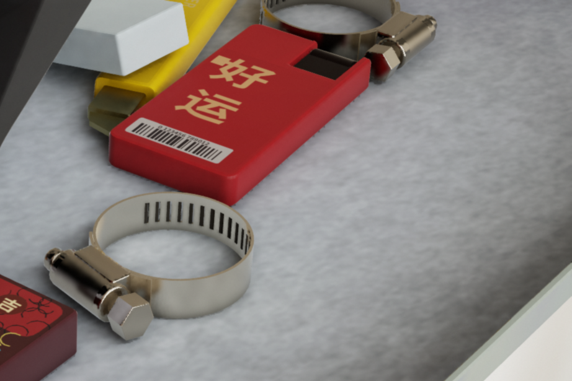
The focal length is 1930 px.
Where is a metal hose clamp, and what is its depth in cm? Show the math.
Position in the image: (126, 292)
Edge pixels: (61, 290), (251, 229)
Apparent span = √((251 - 61)² + (290 - 229)²) = 200 px
Physical span ≈ 4.4 cm
Depth = focal length × physical span / apparent span = 1930 × 4.4 / 200 = 42.5 cm
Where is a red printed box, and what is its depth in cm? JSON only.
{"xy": [252, 126], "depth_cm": 44.9}
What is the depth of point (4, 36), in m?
0.352
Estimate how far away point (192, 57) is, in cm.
48.7
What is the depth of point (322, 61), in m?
0.479
